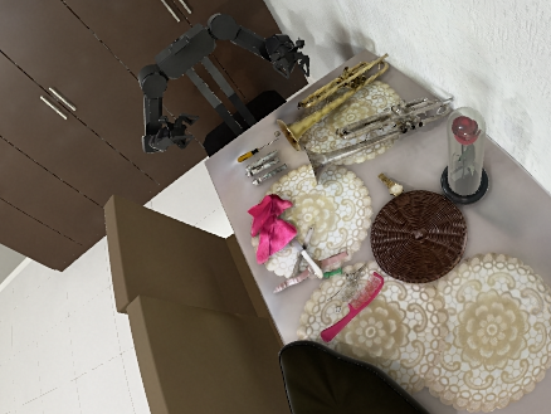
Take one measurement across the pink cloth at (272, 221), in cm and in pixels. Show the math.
Actual size ≈ 17.0 cm
Opposite edges: (268, 195), (277, 251)
Size in the image = √((277 - 268)² + (251 - 195)²) = 57 px
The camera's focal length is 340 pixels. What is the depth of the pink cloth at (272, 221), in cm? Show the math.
Distance from the camera = focal length · actual size / size in the image = 340 · 17.0 / 57 = 101.4 cm
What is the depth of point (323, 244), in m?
0.897
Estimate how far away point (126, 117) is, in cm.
204.8
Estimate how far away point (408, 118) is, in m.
0.896
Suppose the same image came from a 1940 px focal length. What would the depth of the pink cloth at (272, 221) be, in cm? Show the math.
Distance from the camera = focal length · actual size / size in the image = 1940 · 17.0 / 57 = 578.6 cm
